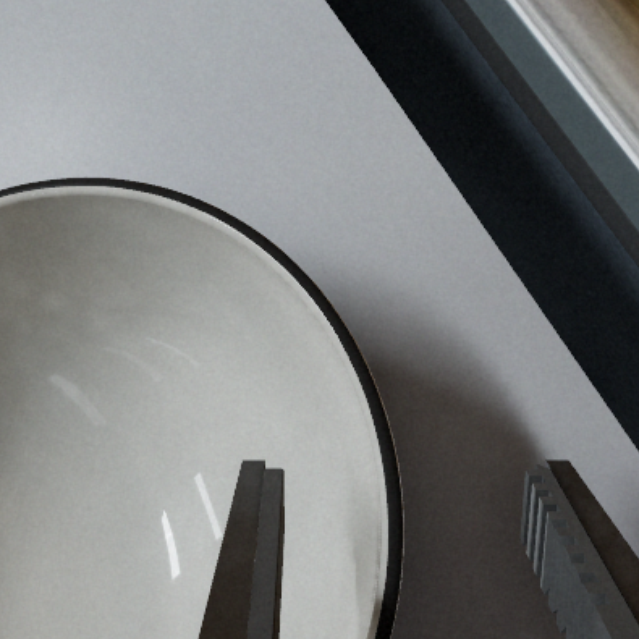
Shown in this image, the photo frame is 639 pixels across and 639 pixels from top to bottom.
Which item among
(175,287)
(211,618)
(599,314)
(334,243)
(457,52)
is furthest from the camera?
(599,314)

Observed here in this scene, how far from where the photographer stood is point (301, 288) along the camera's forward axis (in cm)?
13.2

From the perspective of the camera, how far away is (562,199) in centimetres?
48.6

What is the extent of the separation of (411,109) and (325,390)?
650mm

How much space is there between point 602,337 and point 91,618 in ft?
1.58

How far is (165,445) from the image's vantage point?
7.37 inches

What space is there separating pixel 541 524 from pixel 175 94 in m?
0.15

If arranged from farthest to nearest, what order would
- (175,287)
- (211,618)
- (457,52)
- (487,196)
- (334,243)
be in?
(487,196)
(457,52)
(334,243)
(175,287)
(211,618)

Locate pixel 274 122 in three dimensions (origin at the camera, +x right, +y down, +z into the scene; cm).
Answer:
(-1.1, -5.0, 21.0)

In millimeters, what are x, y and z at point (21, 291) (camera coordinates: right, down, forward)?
(-61, -6, 171)

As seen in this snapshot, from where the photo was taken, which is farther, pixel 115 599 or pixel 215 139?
pixel 215 139

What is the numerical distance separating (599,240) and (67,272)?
36.2 centimetres

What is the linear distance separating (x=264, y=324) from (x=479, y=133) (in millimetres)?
450

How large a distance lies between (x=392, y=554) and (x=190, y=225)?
65mm

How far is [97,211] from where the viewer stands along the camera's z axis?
0.15 meters

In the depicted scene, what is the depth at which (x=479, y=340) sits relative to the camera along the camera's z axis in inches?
7.46

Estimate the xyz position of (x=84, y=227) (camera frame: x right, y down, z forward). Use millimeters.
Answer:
(-44, -17, 157)

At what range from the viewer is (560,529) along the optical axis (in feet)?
0.37

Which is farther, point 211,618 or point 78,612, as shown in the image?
point 78,612

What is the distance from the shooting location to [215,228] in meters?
0.14

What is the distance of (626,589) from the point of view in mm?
101

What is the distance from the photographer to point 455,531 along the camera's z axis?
18.3cm

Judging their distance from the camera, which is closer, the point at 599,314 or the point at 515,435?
the point at 515,435
